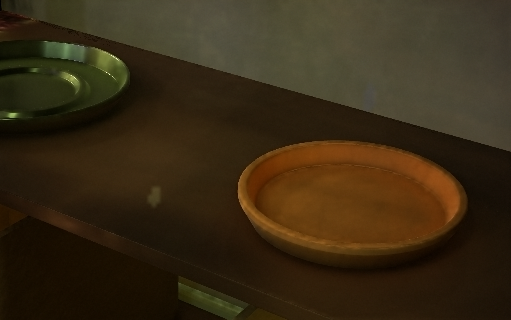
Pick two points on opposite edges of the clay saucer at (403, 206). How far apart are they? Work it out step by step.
True size ≈ 17.4 cm
Opposite edges: (237, 193), (465, 216)
Apparent size = sqrt((465 - 237)^2 + (216 - 193)^2) = 229 px
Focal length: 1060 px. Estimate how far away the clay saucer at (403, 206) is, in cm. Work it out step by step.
Depth = focal length * true size / apparent size = 1060 * 17.4 / 229 = 80.5 cm
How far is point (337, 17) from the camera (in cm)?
101.8
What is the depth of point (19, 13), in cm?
125.9
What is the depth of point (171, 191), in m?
0.873
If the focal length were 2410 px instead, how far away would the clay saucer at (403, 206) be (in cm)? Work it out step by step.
Depth = focal length * true size / apparent size = 2410 * 17.4 / 229 = 183.1 cm
